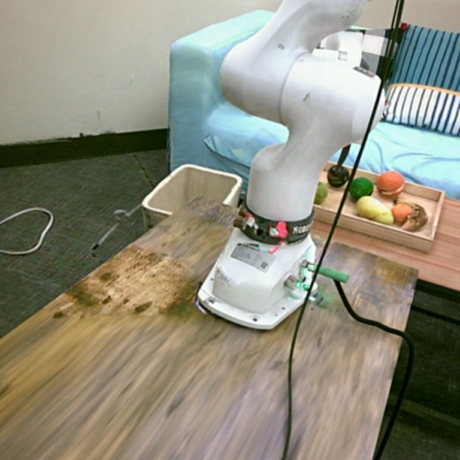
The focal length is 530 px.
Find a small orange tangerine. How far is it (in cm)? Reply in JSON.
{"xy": [398, 211], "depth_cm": 132.7}
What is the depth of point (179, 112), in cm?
196.7
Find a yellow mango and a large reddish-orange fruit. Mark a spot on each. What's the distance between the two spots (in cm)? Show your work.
Yellow mango: at (377, 211), depth: about 129.2 cm
Large reddish-orange fruit: at (396, 180), depth: about 142.1 cm
Gap in the image plane: about 12.4 cm
Depth gap = 142.1 - 129.2 = 12.9 cm
Distance = sqrt(gap in the image plane^2 + depth gap^2) = sqrt(12.4^2 + 12.9^2) = 17.9 cm
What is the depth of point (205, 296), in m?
0.86
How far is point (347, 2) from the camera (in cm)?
70.7
